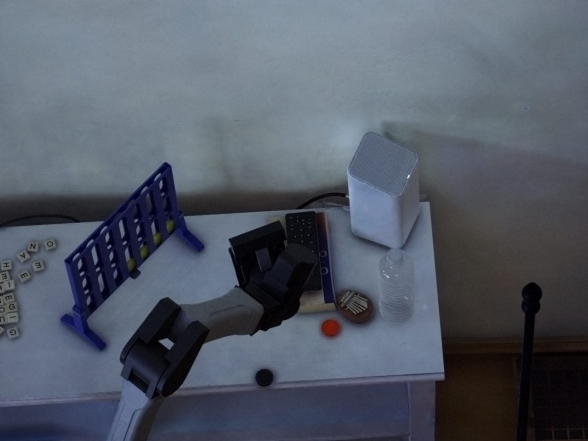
Q: The brown kalimba at (361,307): how wide? (in meters)
A: About 0.07 m.
Q: Looking at this photo, what's the depth of the black power cable at (63,216)? (in meters)
A: Roughly 4.29 m from the viewpoint.
